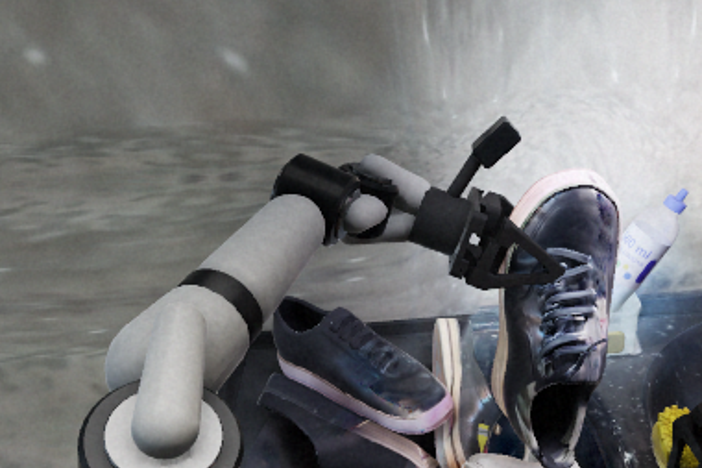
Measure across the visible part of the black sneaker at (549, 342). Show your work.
Actual span: about 28.6 cm
Opposite edges: (535, 456), (573, 168)
Span in pixels = sqrt((573 - 535)^2 + (456 - 168)^2) = 290 px
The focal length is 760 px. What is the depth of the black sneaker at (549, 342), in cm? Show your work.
Depth = focal length * actual span / span in pixels = 760 * 28.6 / 290 = 75.0 cm
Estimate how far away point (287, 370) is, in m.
1.032
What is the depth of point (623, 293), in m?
0.984
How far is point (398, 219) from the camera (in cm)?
70.2
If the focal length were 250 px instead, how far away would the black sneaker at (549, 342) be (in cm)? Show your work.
Depth = focal length * actual span / span in pixels = 250 * 28.6 / 290 = 24.7 cm
